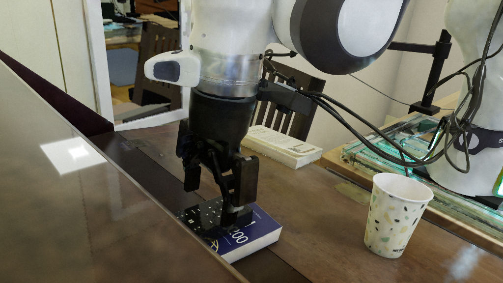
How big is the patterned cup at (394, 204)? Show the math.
Physical size ≈ 13.1 cm
Edge pixels: (371, 251), (408, 177)
Size in pixels = √((408 − 371)² + (251 − 177)²) = 83 px
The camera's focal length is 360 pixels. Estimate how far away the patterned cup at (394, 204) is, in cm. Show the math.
Distance = focal length × physical size / size in pixels = 360 × 13.1 / 83 = 56.8 cm
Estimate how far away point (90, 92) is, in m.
1.227
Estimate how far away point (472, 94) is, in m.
0.573
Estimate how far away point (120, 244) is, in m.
0.168
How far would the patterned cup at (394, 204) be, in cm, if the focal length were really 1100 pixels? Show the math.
Distance = focal length × physical size / size in pixels = 1100 × 13.1 / 83 = 173.6 cm
